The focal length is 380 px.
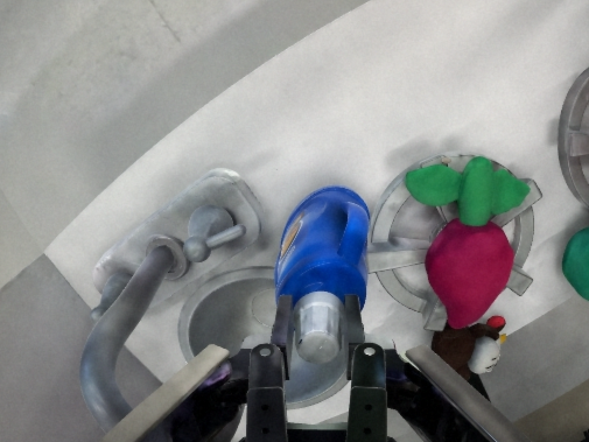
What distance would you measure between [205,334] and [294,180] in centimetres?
18.4

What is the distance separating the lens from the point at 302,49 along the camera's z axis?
0.228m

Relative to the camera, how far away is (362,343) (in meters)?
0.140

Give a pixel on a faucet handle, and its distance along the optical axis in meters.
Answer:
[207,225], 0.229 meters

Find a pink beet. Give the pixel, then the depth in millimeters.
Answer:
(462,278), 215 millimeters

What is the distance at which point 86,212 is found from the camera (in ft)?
0.923

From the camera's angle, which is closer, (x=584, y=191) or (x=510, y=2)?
(x=510, y=2)

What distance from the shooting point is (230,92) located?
242 mm

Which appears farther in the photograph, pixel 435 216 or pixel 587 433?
pixel 587 433

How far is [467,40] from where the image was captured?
0.707 ft

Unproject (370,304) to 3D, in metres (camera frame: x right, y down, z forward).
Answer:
(0.060, 0.067, 0.294)

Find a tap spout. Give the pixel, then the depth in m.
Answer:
[113, 330], 0.178 m

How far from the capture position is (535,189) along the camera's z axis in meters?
0.223

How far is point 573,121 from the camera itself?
0.706 ft

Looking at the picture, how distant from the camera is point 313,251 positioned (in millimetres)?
187

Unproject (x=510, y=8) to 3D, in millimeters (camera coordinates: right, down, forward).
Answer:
(144, -149, 203)

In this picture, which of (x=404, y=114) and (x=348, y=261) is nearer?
(x=348, y=261)

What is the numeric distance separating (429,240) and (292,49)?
16.0 cm

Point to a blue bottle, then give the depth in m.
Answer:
[321,262], 0.176 m

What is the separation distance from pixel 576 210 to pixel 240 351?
0.281 m

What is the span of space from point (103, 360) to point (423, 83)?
24.8cm
